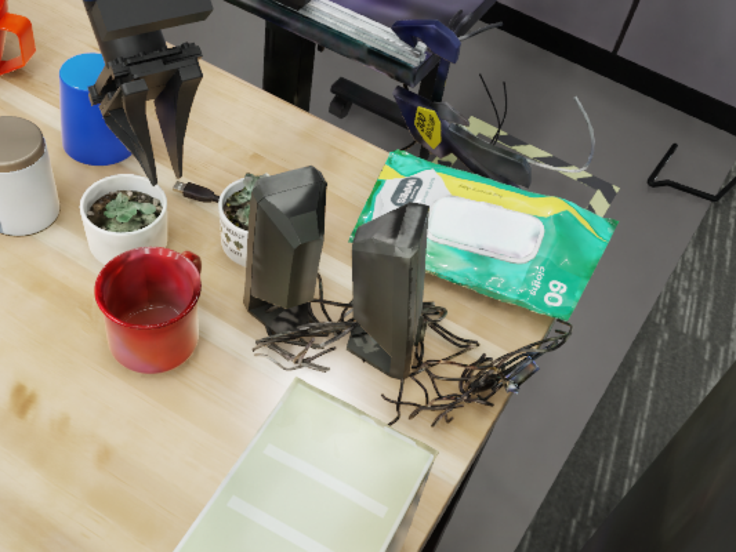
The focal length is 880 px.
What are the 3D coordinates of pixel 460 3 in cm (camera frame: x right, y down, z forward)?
(13.8, -40.6, 130.9)

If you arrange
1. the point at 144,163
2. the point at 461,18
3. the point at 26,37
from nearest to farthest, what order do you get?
the point at 144,163
the point at 26,37
the point at 461,18

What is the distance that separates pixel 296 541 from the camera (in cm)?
54.6

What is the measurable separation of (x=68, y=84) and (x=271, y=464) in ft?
1.624

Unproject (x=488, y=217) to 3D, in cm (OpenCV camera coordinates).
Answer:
(12.4, -6.1, 91.1)

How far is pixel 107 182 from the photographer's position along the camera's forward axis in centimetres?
86.0

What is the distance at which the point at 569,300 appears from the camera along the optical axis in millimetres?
864

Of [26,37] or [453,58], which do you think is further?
[453,58]

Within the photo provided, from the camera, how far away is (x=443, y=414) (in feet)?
2.548

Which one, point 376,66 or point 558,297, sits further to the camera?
point 376,66

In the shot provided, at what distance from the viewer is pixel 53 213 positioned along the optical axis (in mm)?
877

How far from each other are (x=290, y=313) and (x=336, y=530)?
1.051 ft

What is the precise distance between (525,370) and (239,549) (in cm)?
34.5

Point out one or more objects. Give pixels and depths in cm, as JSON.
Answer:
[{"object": "cylinder", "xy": [22, 178], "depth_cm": 81.5}, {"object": "black cable", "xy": [187, 191], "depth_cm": 92.3}, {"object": "green packet", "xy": [544, 272], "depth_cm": 87.8}, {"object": "black speaker", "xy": [275, 276], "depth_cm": 76.7}]

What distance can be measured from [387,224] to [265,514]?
26.6 cm

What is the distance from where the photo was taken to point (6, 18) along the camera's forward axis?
3.171 feet

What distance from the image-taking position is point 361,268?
0.737 m

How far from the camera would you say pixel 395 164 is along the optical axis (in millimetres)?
975
